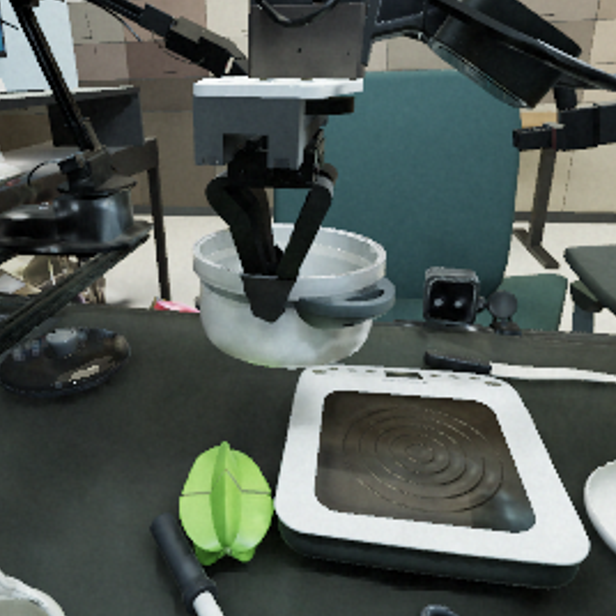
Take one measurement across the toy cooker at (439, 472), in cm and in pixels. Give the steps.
Real size ~ 15.3 cm
Endpoints: (283, 453), (563, 488)
Size in the image = sqrt((563 - 283)**2 + (488 - 453)**2) = 282 px
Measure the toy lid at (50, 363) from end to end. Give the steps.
Real size ~ 11.1 cm
Endpoints: (0, 363), (126, 363)
Size in the image = 126 - 0 = 126 px
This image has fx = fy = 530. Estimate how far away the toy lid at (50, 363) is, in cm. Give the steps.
Depth = focal length * real size / size in the image = 530 * 11.1 / 126 = 46.7 cm
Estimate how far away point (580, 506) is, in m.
0.315
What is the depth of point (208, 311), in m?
0.304
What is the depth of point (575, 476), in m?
0.338
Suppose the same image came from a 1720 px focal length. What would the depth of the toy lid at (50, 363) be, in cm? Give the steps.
Depth = focal length * real size / size in the image = 1720 * 11.1 / 126 = 151.5 cm
